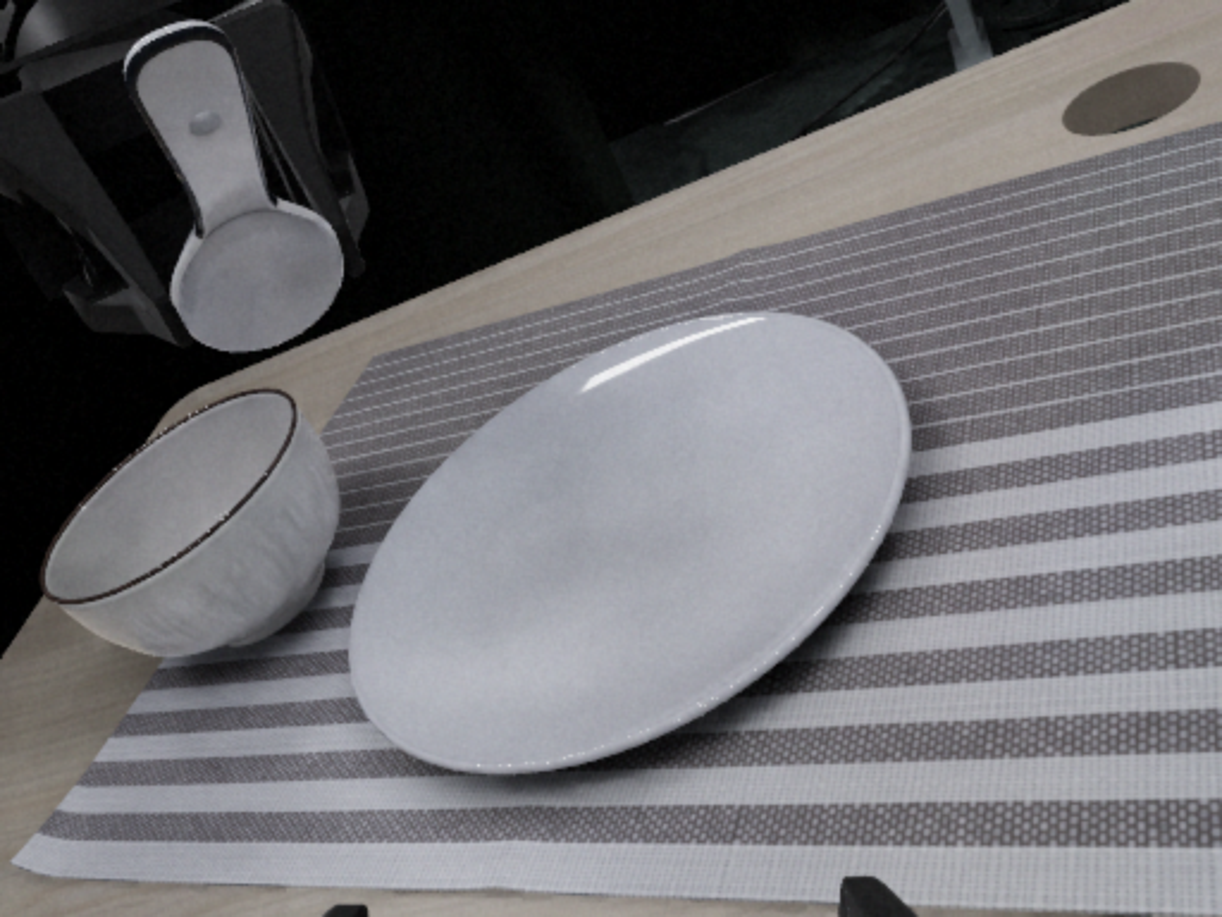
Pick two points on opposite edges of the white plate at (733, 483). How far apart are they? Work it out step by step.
Physical size: about 19.7 cm
Opposite edges: (369, 718), (891, 370)
Size in pixels = sqrt((891 - 369)^2 + (718 - 370)^2) = 627 px
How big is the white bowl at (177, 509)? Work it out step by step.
Physical size: about 10.5 cm
Opposite edges: (81, 623), (329, 458)
Size in pixels = sqrt((329 - 81)^2 + (623 - 458)^2) = 298 px
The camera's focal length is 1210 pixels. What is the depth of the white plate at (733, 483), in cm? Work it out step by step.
Depth = focal length * physical size / size in pixels = 1210 * 19.7 / 627 = 38.0 cm
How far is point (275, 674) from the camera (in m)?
0.453
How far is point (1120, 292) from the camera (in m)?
0.384
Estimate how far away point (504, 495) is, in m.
0.452
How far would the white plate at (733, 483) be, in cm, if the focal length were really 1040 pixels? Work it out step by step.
Depth = focal length * physical size / size in pixels = 1040 * 19.7 / 627 = 32.7 cm
